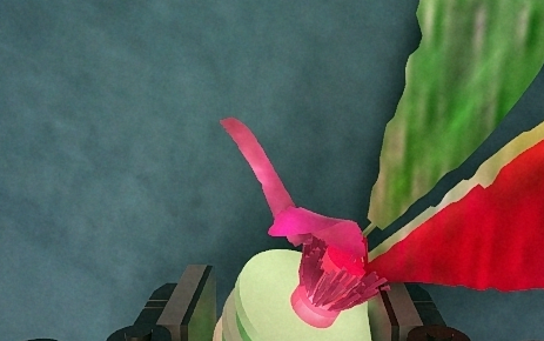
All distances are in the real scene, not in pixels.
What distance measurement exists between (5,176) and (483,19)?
0.156 m

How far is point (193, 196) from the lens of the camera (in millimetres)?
175

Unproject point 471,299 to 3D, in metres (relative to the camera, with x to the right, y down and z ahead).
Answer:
(0.057, 0.037, 0.162)

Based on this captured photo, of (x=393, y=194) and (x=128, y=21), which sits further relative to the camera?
(x=128, y=21)

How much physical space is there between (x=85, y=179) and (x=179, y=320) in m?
0.079

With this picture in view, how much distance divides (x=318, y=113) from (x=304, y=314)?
5.3 cm

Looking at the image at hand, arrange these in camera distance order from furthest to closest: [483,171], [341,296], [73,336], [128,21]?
[73,336] > [128,21] > [341,296] > [483,171]

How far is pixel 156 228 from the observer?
0.601ft

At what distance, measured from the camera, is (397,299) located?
0.426 ft

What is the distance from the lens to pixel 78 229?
19.2cm

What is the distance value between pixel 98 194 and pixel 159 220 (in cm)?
2.1

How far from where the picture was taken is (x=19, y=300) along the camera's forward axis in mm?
211

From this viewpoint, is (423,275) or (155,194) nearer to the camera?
(423,275)

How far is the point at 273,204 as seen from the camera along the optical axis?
0.429 feet

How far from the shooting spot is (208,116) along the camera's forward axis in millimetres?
164

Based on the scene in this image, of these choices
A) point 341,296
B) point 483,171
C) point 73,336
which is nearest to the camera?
point 483,171

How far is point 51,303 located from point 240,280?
96 millimetres

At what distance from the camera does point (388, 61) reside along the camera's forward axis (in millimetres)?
145

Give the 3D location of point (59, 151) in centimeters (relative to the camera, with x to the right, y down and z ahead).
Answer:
(-6.6, -0.6, 18.3)

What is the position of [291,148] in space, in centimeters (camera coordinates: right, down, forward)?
(0.6, -0.6, 16.1)

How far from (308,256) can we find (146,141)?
6.7 centimetres

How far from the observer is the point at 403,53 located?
143mm

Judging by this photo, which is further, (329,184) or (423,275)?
(329,184)
